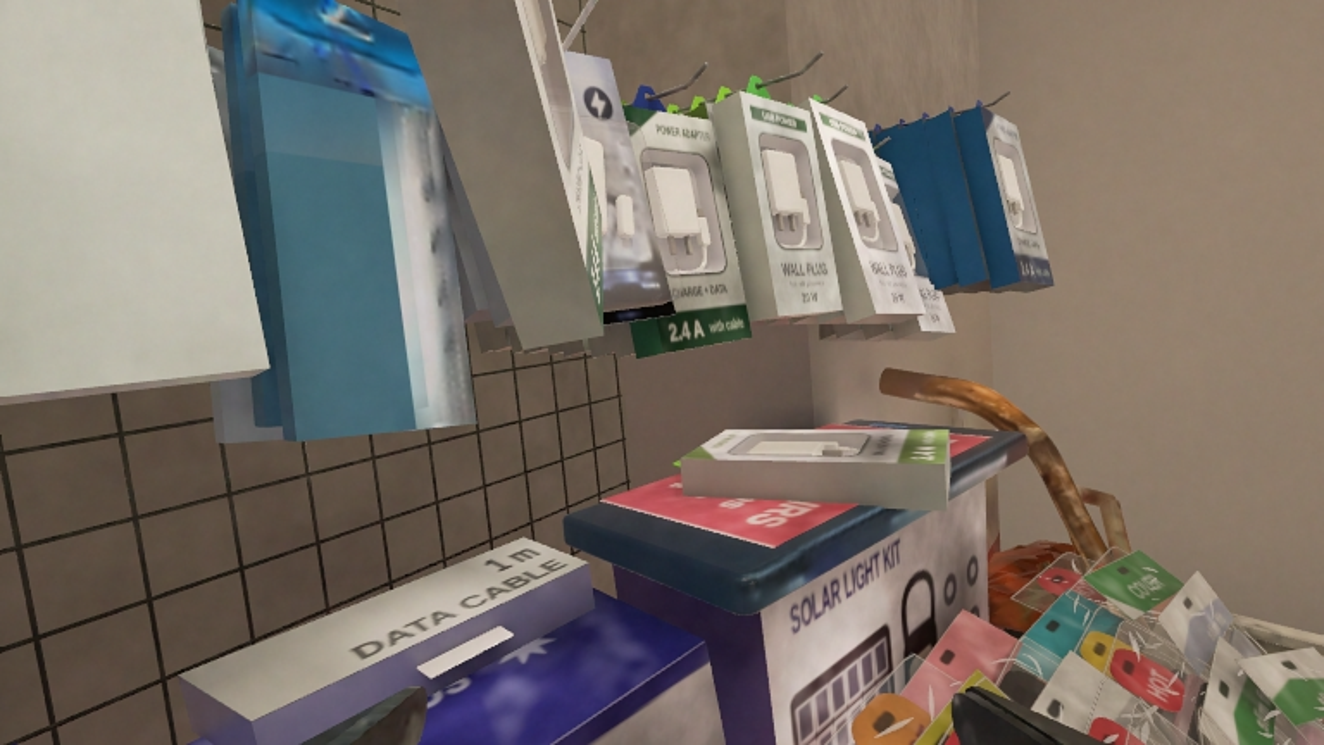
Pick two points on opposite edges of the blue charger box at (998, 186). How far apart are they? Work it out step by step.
Actual size ≈ 19.7 cm
Edge pixels: (978, 100), (1024, 292)
Size in the image = √((1024 − 978)² + (292 − 100)²) = 197 px
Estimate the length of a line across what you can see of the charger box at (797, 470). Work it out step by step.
Actual size ≈ 16.2 cm
Edge pixels: (681, 470), (949, 470)
Size in the image = 949 − 681 = 268 px
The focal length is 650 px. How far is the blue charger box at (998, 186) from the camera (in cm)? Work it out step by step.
Depth = focal length × actual size / size in the image = 650 × 19.7 / 197 = 65.0 cm
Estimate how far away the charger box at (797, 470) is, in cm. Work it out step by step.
Depth = focal length × actual size / size in the image = 650 × 16.2 / 268 = 39.3 cm
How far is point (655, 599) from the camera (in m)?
0.413
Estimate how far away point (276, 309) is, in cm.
28.0
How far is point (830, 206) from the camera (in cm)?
54.9
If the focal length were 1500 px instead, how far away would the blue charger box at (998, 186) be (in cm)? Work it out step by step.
Depth = focal length × actual size / size in the image = 1500 × 19.7 / 197 = 150.0 cm
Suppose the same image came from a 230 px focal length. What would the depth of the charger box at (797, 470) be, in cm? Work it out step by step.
Depth = focal length × actual size / size in the image = 230 × 16.2 / 268 = 13.9 cm
